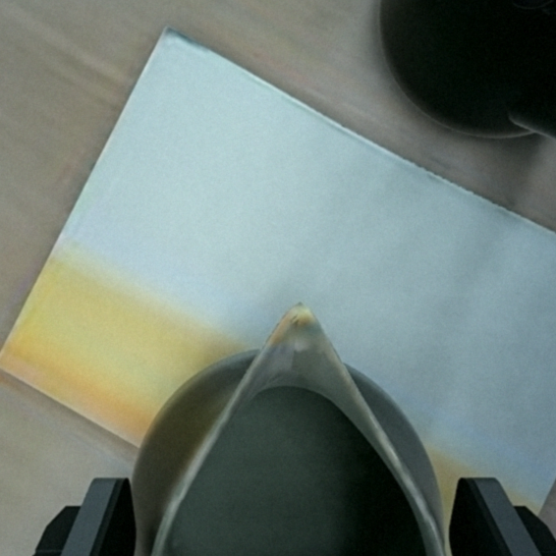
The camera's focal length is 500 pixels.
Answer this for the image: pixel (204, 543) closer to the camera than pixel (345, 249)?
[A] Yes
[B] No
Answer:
[A]
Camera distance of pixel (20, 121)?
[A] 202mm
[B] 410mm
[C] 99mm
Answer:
[A]
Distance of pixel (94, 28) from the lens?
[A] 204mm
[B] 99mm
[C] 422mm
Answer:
[A]
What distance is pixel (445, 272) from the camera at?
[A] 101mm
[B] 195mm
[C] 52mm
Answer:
[B]
